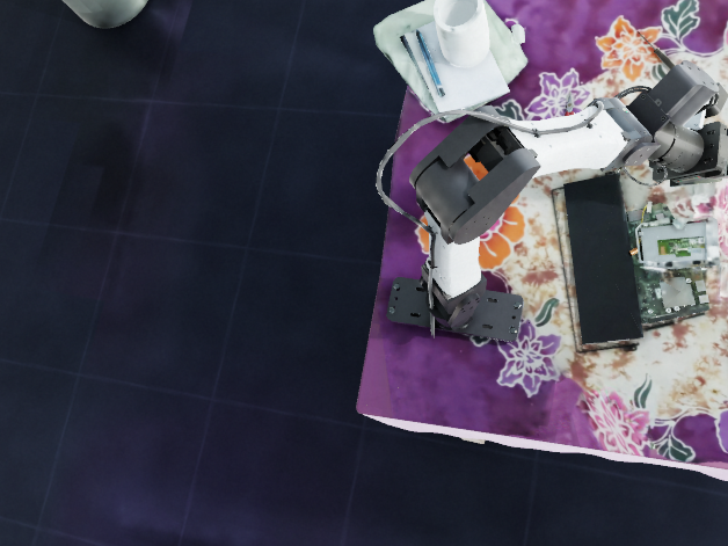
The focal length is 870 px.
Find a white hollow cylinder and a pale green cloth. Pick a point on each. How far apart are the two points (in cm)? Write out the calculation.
White hollow cylinder: at (450, 9), depth ≈ 138.8 cm
Pale green cloth: at (387, 43), depth ≈ 148.4 cm
Gap across the image ≈ 9.7 cm
Depth gap = 148.4 − 138.8 = 9.6 cm
Total distance = √(gap across the image² + depth gap²) = √(9.7² + 9.6²) = 13.6 cm
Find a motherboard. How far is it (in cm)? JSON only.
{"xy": [683, 284], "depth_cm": 123.4}
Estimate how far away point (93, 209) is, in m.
2.488
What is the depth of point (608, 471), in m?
1.888
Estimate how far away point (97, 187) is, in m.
2.505
